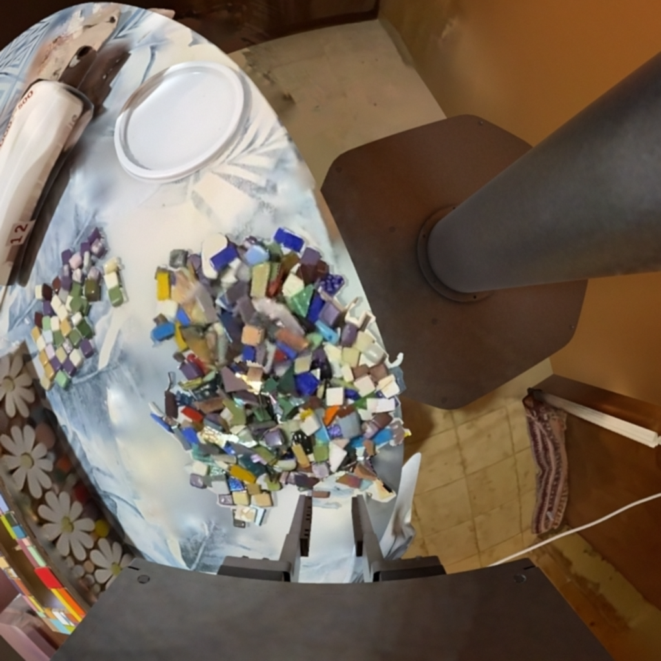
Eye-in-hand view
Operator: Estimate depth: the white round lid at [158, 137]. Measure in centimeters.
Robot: ~22.3cm.
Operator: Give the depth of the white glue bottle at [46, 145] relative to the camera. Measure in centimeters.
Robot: ~18.2cm.
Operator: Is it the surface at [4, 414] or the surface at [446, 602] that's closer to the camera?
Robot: The surface at [446, 602].
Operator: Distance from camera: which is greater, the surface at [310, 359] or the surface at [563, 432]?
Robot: The surface at [563, 432].
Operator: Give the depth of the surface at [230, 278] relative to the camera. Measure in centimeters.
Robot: ~22.2cm.
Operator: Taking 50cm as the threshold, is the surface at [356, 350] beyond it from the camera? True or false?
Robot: False.
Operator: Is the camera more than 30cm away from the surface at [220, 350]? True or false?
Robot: False.
